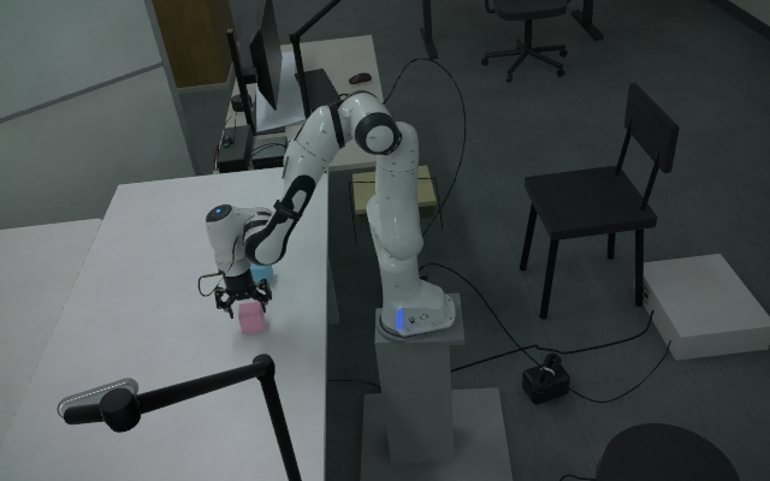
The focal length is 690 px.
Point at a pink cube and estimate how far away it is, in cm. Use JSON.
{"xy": [253, 320], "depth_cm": 191.2}
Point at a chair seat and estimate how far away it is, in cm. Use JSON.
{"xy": [552, 196], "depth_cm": 285.0}
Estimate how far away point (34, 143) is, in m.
2.711
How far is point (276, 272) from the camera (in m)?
2.153
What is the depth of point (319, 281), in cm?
209.6
